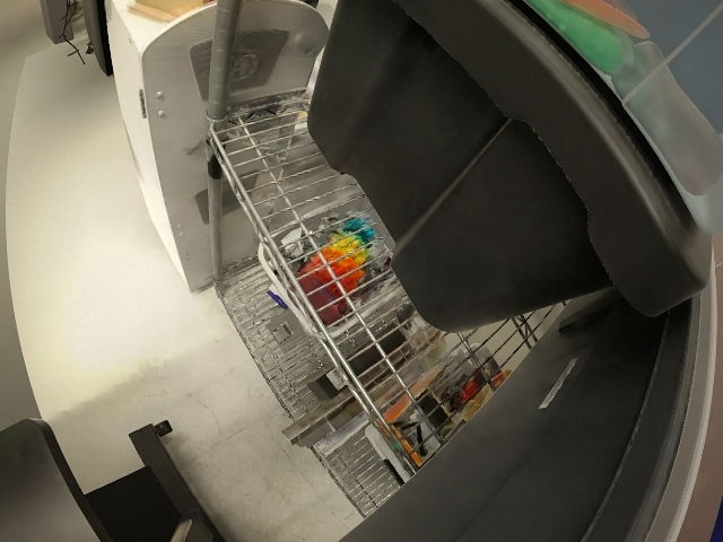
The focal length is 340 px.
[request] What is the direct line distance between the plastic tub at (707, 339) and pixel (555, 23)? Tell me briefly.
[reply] That's roughly 21.6 cm.
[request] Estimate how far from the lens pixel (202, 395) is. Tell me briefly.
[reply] Maybe 84.1 cm.
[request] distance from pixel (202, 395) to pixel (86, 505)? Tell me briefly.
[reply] approx 71.9 cm
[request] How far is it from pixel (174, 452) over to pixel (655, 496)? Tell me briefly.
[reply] It comes to 101.0 cm.
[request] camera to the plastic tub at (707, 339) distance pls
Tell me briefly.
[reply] Estimated at 13.3 cm.
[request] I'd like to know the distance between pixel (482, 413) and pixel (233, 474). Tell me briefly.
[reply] Estimated: 78.5 cm.
